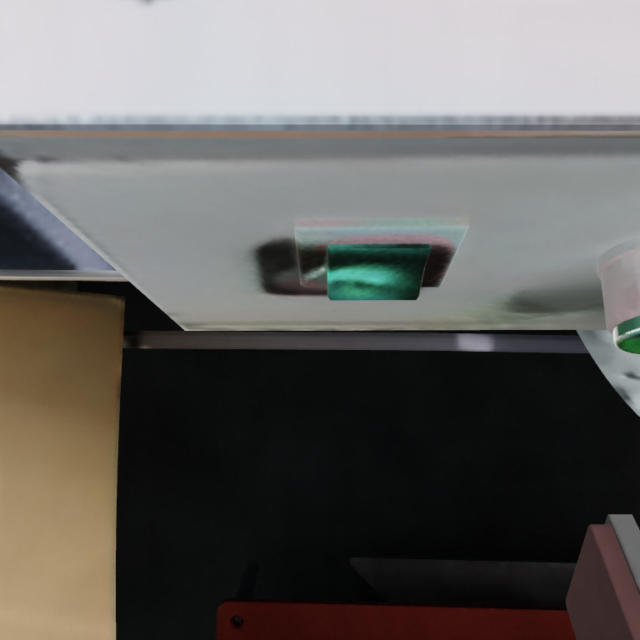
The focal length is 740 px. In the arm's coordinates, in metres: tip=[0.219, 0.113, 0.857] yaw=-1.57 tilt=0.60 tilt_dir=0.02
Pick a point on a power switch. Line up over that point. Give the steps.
Power switch: pixel (351, 267)
Spot straight below the gripper: (320, 344)
Error right in the image ≈ 0.013 m
Error up in the image ≈ 0.046 m
Image right, in the arm's axes = (cos(yaw), sin(yaw)) = (cos(-1.57), sin(-1.57)) = (0.001, -1.000)
Image up, in the arm's axes = (-sin(yaw), cos(yaw)) = (1.000, 0.001)
Move = error right · image right + error up · image up = 0.013 · (0.001, -1.000) + 0.046 · (1.000, 0.001) = (0.046, -0.013) m
Goal = tip + move = (0.219, 0.113) + (0.046, -0.013) = (0.265, 0.100) m
Length of the move = √(0.046² + (-0.013)²) = 0.048 m
Lined up before moving (within 0.02 m)? 0.048 ≥ 0.02, so no
